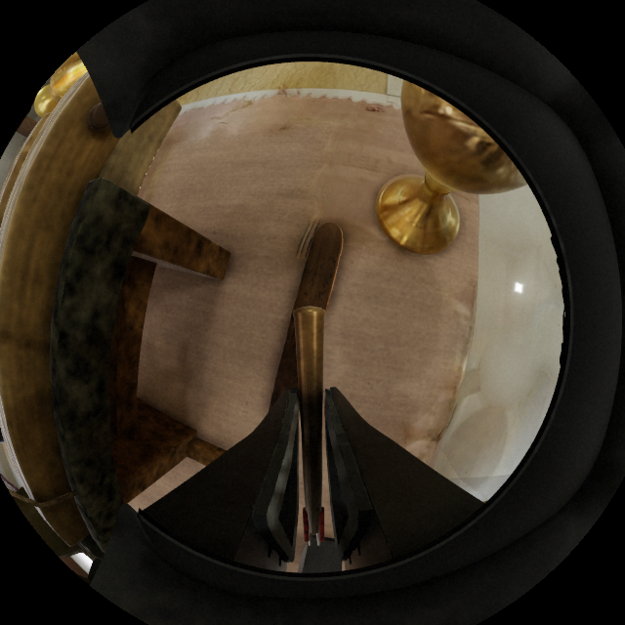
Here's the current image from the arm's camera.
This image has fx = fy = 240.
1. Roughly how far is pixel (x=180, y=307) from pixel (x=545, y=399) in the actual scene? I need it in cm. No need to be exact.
59
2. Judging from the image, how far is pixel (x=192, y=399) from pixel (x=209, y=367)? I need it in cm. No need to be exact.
6
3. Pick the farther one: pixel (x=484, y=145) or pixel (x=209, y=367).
pixel (x=209, y=367)
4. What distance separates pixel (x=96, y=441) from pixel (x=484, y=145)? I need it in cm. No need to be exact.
29
